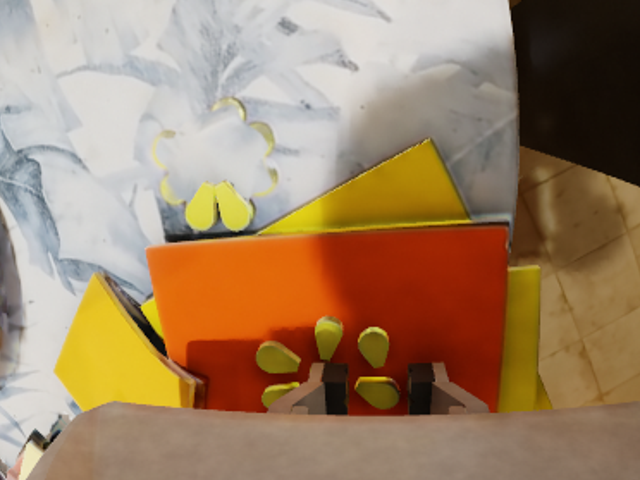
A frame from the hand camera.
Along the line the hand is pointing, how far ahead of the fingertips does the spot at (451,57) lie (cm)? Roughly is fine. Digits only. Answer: 2
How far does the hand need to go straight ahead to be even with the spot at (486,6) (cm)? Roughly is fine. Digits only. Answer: 2
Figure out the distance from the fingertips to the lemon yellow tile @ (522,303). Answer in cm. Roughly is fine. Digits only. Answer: 7
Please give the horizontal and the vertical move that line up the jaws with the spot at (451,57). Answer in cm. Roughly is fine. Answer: 3 right and 13 up
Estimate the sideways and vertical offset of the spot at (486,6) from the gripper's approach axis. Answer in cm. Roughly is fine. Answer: 4 right and 15 up
